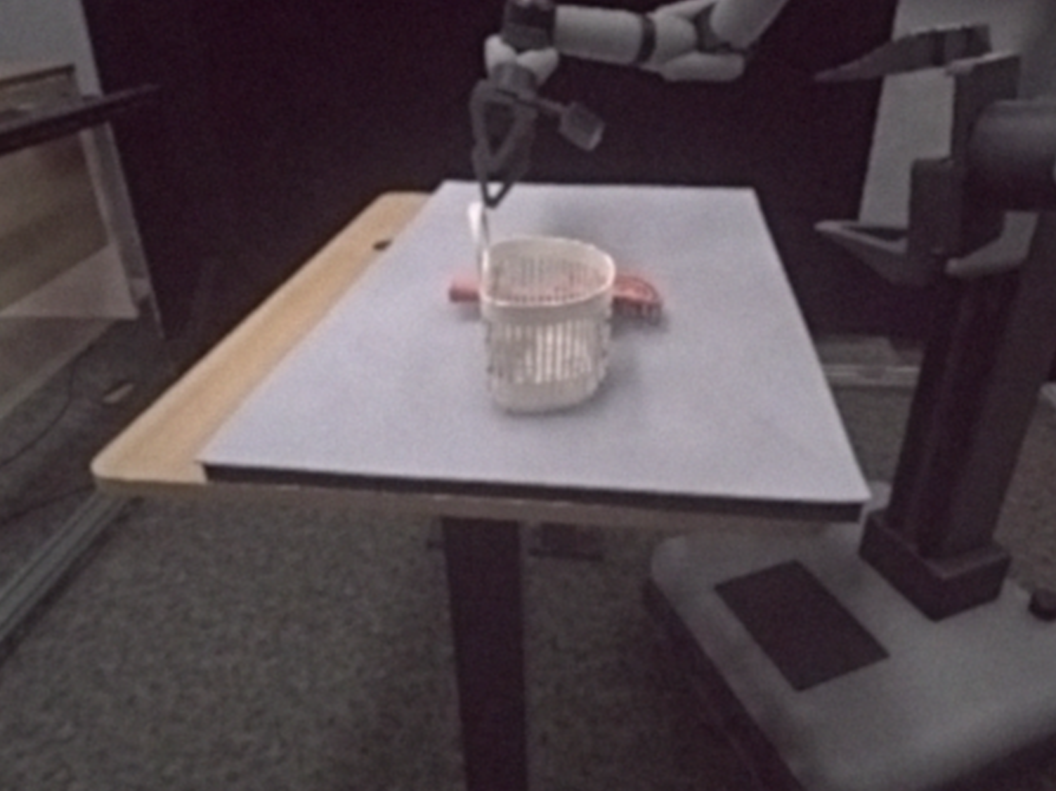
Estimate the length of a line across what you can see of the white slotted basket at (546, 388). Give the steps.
True size ≈ 10.6 cm
Opposite edges: (481, 309), (611, 294)
Size in the image = √((611 - 481)² + (309 - 294)²) = 131 px
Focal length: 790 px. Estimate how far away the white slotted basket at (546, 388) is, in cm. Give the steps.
Depth = focal length × true size / size in the image = 790 × 10.6 / 131 = 63.9 cm
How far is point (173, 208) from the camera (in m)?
2.113
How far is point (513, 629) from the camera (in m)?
0.743
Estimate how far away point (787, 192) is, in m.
2.091
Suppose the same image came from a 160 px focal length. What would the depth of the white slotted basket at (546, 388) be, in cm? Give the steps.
Depth = focal length × true size / size in the image = 160 × 10.6 / 131 = 12.9 cm
